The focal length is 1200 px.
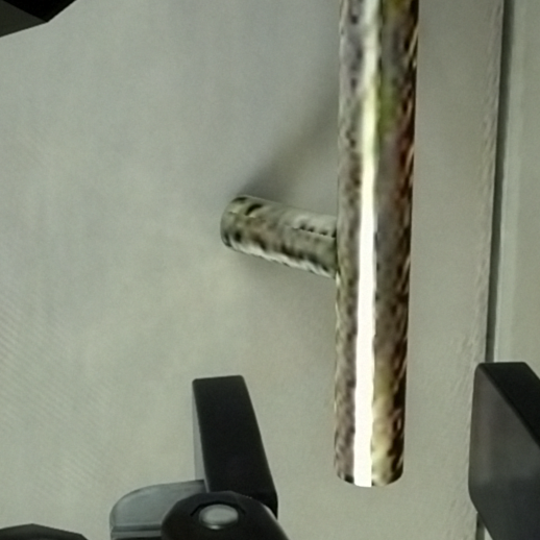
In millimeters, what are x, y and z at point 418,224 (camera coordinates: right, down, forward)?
(30, -9, 250)

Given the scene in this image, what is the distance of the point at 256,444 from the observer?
0.15 m

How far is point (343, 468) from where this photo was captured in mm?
201

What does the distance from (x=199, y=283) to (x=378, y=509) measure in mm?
81

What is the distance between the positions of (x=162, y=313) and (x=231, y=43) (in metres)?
0.05

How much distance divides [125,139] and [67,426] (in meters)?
0.05

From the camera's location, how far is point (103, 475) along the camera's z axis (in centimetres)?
20.3

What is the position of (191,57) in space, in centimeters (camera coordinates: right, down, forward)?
(-1.3, -3.5, 19.7)

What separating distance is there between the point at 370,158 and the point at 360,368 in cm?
3.4

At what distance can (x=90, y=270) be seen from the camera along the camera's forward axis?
19.1 cm

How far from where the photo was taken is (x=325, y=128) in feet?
0.73

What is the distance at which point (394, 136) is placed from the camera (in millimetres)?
181

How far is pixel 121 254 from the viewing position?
0.20m

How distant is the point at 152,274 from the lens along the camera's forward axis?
0.20 meters

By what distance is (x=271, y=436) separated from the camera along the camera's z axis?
0.762 ft

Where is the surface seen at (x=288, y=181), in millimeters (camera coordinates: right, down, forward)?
(3, -16, 220)
